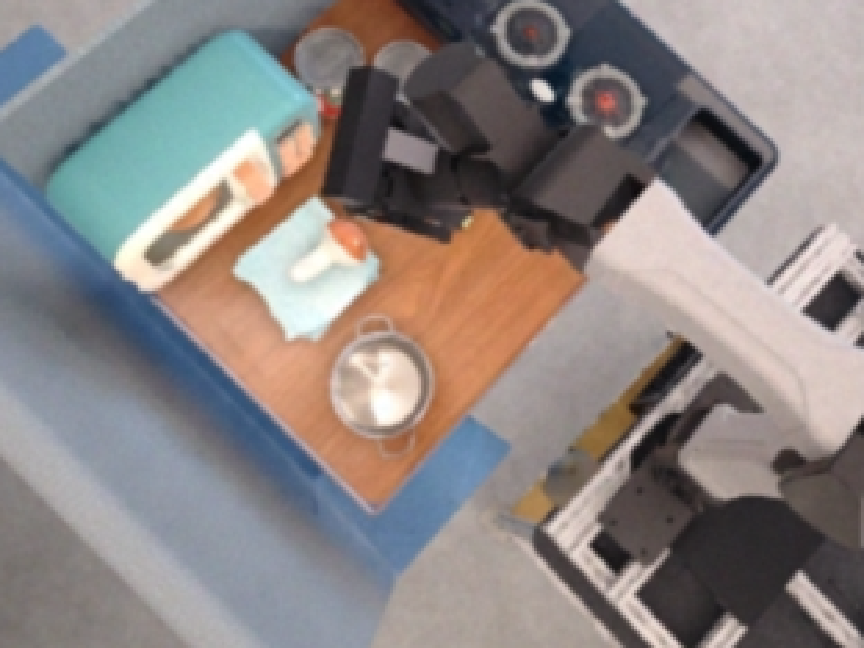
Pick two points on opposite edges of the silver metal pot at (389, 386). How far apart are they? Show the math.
Actual span ≈ 10.0 cm
Opposite edges: (349, 428), (418, 346)
Span in pixels = √((418 - 349)² + (428 - 346)²) = 107 px
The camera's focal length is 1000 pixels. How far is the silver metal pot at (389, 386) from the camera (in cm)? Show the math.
Distance from the camera = focal length · actual span / span in pixels = 1000 · 10.0 / 107 = 93.5 cm
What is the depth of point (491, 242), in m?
1.048
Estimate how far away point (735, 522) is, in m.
1.001
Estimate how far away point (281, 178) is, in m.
1.016
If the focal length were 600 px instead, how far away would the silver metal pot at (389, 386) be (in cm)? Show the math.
Distance from the camera = focal length · actual span / span in pixels = 600 · 10.0 / 107 = 56.1 cm
